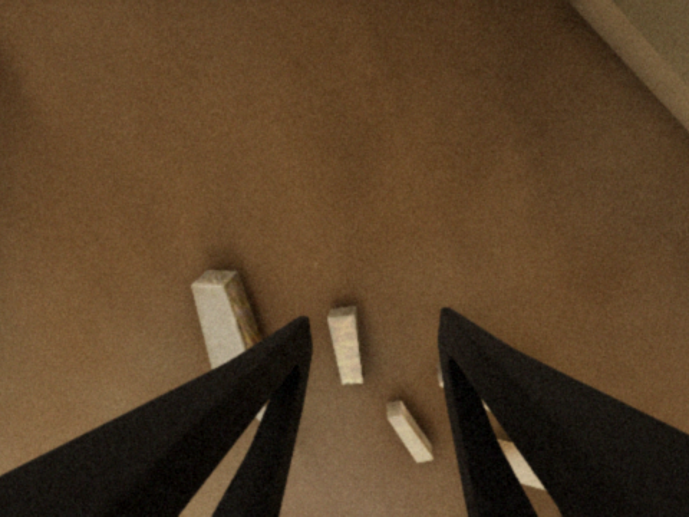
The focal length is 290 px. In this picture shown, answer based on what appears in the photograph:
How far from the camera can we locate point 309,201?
11.8 centimetres

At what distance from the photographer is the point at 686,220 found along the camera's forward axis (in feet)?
0.318

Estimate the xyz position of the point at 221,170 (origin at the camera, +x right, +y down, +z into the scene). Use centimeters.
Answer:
(-4.5, -3.4, 11.8)

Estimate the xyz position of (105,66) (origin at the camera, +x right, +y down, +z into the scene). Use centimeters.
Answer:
(-7.7, -6.4, 10.8)

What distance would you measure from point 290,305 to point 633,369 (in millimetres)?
182

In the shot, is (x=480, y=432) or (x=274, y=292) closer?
(x=480, y=432)

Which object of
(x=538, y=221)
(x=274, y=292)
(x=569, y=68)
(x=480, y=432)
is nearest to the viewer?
(x=480, y=432)

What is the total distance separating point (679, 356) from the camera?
0.408ft

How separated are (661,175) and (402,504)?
25.9 centimetres

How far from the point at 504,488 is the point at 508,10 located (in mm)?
128

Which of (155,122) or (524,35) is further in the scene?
(155,122)

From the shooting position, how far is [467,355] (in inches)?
2.35

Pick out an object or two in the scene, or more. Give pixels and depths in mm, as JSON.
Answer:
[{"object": "small wooden scrap", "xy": [340, 336], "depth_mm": 137}]

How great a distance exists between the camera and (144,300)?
0.153 metres

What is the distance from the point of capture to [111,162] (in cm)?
12.3

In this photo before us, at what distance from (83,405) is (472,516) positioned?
229 millimetres

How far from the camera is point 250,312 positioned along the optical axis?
14.5cm

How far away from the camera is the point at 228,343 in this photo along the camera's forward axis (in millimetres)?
140
